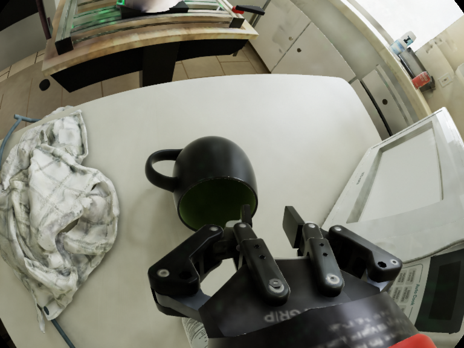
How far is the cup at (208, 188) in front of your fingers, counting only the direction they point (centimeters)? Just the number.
12.9
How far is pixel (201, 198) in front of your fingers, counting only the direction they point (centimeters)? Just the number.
11.2
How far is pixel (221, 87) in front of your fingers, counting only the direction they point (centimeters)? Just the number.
25.2
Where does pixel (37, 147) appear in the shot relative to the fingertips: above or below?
Above.
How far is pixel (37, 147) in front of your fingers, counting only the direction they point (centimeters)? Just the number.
2.8
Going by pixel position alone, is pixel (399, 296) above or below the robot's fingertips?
Below.
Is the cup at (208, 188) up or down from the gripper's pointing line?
down
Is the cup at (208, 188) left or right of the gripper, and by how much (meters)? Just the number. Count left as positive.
+0.069
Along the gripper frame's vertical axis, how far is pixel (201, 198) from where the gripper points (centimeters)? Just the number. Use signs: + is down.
+2.8
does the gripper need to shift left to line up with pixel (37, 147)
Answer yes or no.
Yes.
